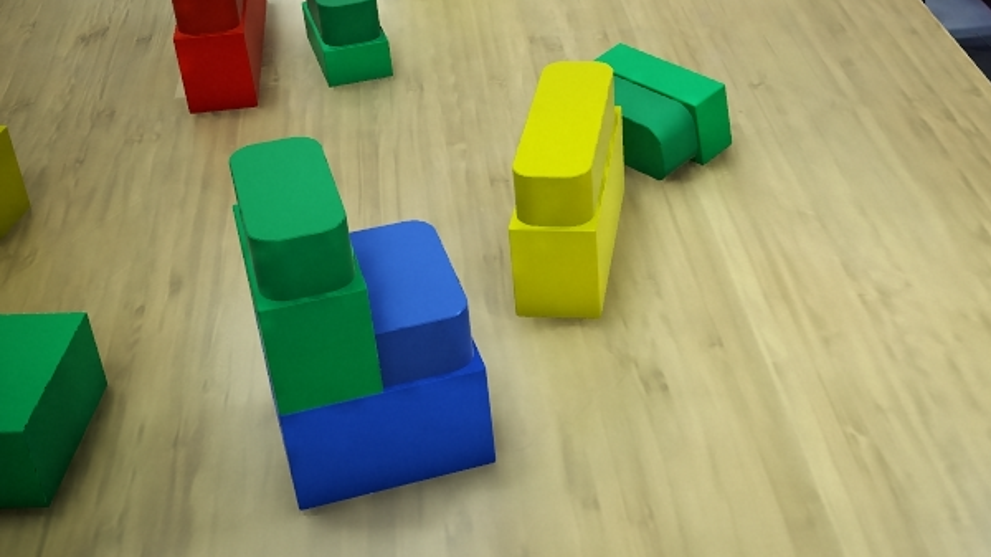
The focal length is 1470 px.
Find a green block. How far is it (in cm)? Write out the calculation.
Pixel: (316, 338)
Edges: (274, 140), (334, 403)
Apparent size = sqrt((334 - 274)**2 + (403 - 140)**2) = 270 px
Actual size ~ 8.3 cm
Depth = focal length * actual size / apparent size = 1470 * 8.3 / 270 = 45.2 cm
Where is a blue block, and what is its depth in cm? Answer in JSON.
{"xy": [448, 366], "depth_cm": 44.7}
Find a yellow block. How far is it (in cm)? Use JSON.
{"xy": [564, 276], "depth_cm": 52.7}
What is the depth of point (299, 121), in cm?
67.3
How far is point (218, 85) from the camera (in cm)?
67.7
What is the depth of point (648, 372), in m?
0.509
